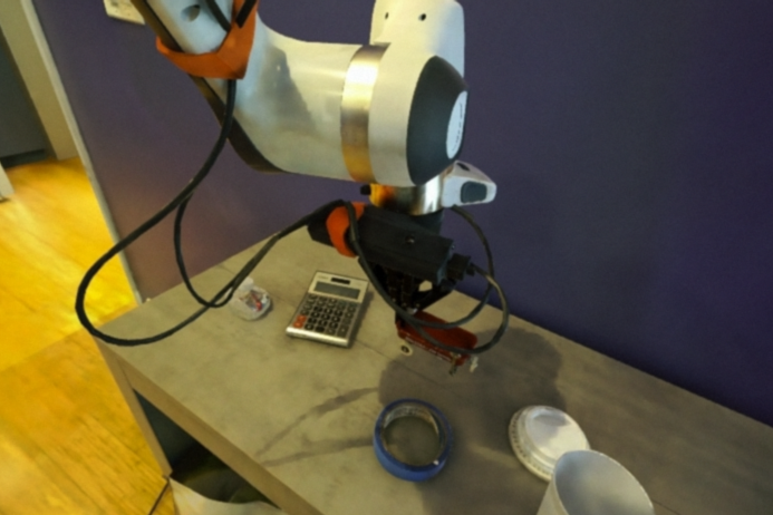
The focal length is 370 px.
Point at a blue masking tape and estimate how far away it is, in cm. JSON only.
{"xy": [399, 408], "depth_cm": 48.3}
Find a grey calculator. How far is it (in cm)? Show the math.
Position in the image: (318, 322)
Endpoints: (301, 302), (360, 315)
Size in pixels = sqrt((360 - 301)^2 + (315 - 302)^2) = 60 px
Real size: about 10.4 cm
Depth = focal length * real size / size in pixels = 370 * 10.4 / 60 = 64.1 cm
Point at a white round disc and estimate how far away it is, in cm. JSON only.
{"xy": [548, 478], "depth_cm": 44.1}
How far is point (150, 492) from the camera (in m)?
1.057
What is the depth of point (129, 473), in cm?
109.1
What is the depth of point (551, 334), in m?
0.655
